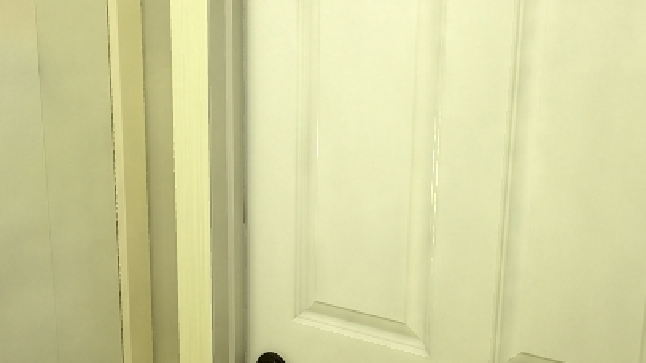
The distance from the camera to pixel (x=93, y=78) is 1.42m.
Along the camera's viewing axis, pixel (x=419, y=308) is 1.41m out.
In camera coordinates, pixel (x=328, y=164) has a depth of 1.43m.
The real-world distance between pixel (x=363, y=319) and pixel (x=93, y=78) is approximately 0.58m.
